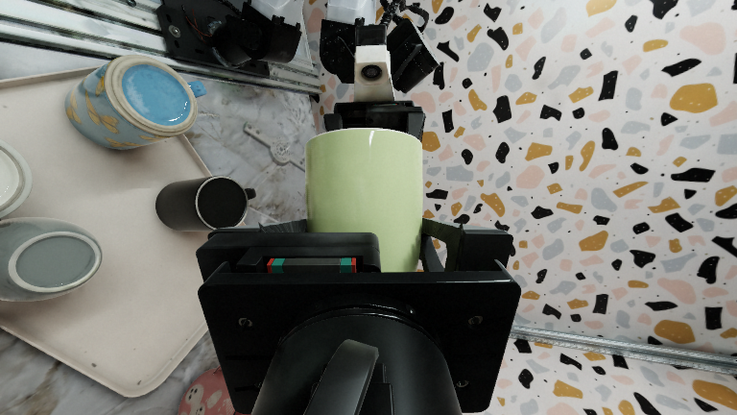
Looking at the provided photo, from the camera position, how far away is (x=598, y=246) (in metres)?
0.592

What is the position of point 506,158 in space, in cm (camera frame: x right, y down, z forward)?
(34.0, -12.2, 62.3)

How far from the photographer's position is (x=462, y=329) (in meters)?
0.084

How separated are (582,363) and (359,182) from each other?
0.782 m

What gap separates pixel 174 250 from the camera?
0.386m

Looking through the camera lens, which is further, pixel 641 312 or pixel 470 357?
pixel 641 312

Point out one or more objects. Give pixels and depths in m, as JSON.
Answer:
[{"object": "blue mug", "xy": [163, 111], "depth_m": 0.285}, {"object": "grey mug", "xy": [59, 263], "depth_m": 0.219}, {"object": "black mug", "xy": [228, 198], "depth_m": 0.370}]

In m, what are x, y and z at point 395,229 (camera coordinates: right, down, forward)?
(0.015, 0.012, 0.142)

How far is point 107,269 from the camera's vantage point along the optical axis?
319 mm

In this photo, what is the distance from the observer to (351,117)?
323 millimetres

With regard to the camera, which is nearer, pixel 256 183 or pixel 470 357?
pixel 470 357

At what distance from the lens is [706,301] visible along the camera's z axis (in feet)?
1.754

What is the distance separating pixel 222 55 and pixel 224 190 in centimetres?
26.3

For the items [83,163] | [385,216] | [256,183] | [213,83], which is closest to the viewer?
[385,216]

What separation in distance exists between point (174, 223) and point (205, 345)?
22.0cm

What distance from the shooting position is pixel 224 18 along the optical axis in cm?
47.4

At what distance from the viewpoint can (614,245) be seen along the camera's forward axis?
0.579 metres

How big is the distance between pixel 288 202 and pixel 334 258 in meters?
0.557
